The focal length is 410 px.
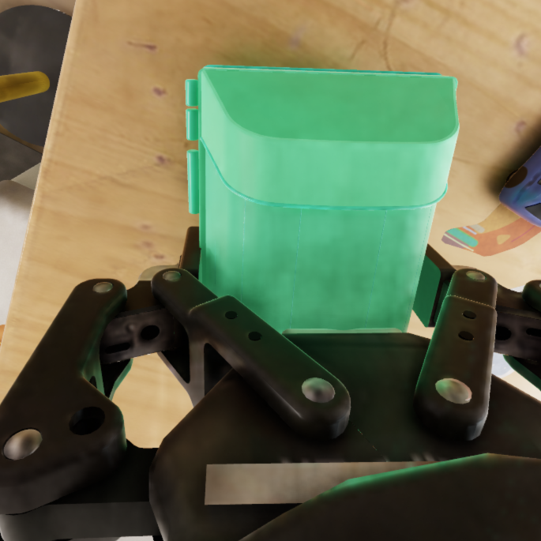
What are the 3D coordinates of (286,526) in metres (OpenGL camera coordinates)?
(0.001, -0.025, -0.045)

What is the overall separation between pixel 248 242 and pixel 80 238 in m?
0.138

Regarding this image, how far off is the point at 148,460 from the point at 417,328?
0.212m

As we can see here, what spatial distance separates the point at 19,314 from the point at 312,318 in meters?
0.192

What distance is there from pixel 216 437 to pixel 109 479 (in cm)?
1.9

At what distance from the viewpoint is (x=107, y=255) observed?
0.215 metres

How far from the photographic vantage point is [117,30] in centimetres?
16.1

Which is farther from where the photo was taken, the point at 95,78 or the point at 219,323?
the point at 95,78

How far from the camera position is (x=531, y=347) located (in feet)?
0.411

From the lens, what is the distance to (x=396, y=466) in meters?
0.070

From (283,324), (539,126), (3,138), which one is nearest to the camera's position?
(283,324)

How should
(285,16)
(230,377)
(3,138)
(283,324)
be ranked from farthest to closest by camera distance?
(3,138) → (285,16) → (283,324) → (230,377)

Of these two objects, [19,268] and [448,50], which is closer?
[448,50]

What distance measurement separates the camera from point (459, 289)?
0.118 meters

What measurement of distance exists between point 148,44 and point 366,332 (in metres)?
0.151

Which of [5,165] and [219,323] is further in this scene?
[5,165]

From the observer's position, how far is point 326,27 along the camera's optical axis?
0.169 m

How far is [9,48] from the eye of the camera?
885 millimetres

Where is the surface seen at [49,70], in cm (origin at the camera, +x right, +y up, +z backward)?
(-54.5, 49.1, -91.1)

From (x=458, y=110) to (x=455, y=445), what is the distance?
0.554 feet

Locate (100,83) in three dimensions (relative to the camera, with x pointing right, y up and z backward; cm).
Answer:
(-7.8, 8.5, -17.1)

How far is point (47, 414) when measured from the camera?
7.3 cm

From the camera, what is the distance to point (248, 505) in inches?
2.54
